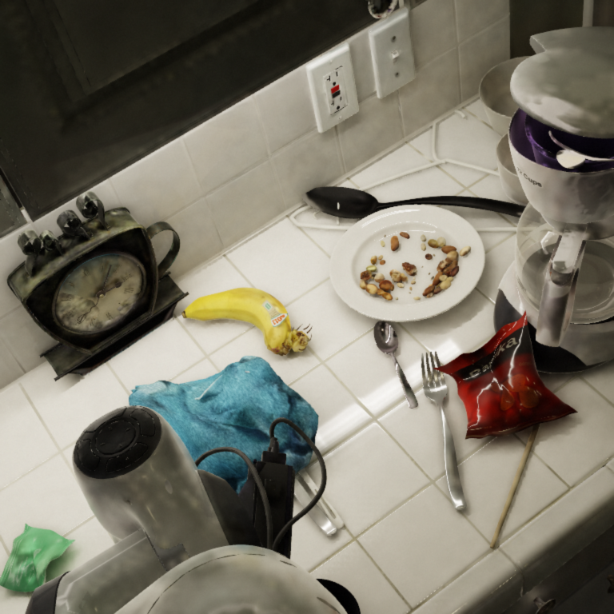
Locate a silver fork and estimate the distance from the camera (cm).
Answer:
[440,394], 117.0 cm

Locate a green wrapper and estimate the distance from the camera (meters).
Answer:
(26, 569), 1.110 meters

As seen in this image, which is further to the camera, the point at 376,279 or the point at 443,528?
the point at 376,279

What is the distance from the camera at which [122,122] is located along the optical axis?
2.541 ft

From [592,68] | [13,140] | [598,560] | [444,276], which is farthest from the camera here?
[444,276]

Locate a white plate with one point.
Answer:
(351, 245)

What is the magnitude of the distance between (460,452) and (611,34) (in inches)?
19.42

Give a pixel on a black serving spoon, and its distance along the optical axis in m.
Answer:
[349, 199], 1.408 m

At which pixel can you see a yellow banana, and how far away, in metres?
(224, 307), 1.288 metres

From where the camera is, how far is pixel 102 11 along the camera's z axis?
0.707 metres

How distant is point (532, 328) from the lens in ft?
3.796

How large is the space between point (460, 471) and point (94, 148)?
1.890 ft

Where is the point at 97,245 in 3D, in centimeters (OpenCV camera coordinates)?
(-25.6, -7.6, 117.2)

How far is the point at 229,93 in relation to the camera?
2.690ft

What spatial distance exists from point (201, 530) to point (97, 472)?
0.086 m

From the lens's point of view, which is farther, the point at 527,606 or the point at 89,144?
the point at 527,606

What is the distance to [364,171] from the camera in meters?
1.445

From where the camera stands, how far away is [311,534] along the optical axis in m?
1.090

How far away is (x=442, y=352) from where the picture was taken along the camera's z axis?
3.981 feet

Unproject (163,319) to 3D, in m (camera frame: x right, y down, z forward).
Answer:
(-0.197, 0.017, 1.320)

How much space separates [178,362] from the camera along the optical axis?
1.279m

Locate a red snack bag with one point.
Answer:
(500, 375)

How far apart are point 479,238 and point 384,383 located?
0.802ft
